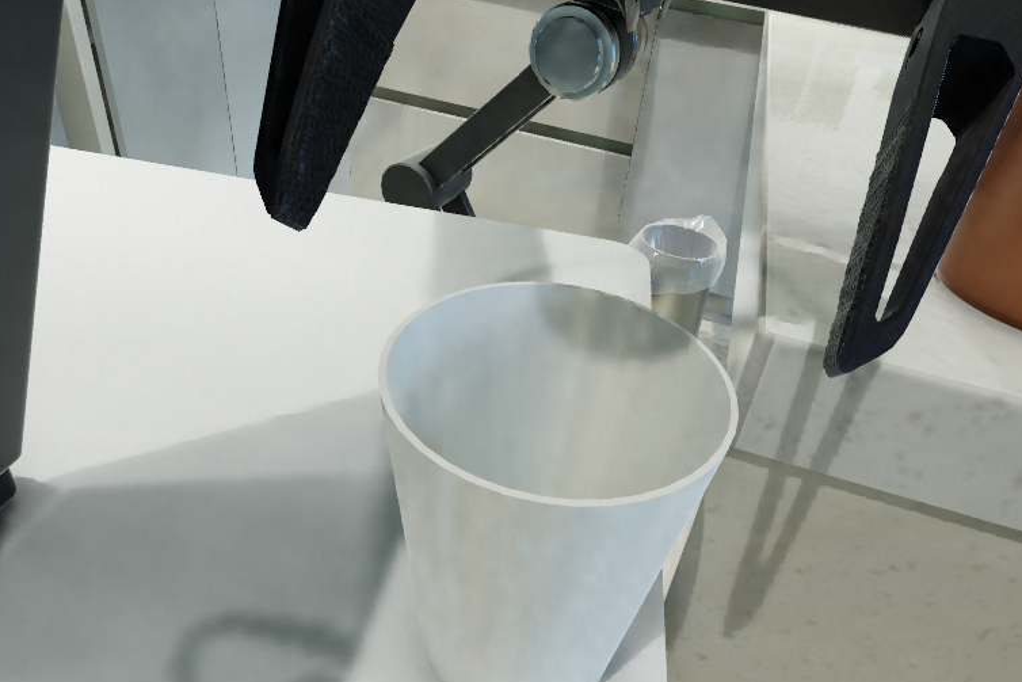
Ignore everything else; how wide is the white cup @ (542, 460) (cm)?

Maybe 6.4 centimeters.

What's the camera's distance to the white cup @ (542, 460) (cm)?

About 19.5 centimeters from the camera.

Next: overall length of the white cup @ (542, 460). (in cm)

Probably 9.6 centimeters.

